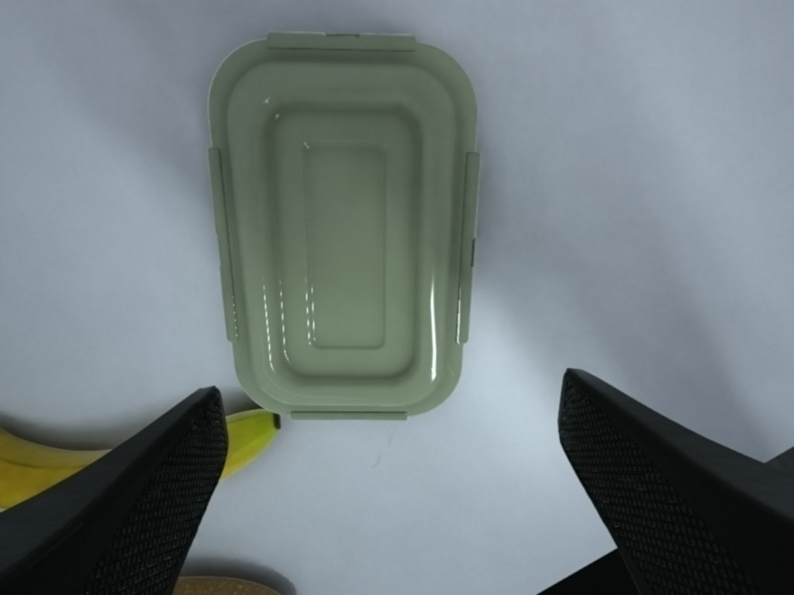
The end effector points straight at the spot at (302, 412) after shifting 4.0 cm left and 4.6 cm down.
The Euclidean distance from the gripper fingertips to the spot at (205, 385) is 16.4 cm.
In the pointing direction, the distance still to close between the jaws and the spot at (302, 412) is 5.8 cm.
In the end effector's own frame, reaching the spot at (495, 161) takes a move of 5.7 cm right, 5.9 cm up and 11.6 cm forward.
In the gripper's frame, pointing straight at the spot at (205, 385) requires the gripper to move down.
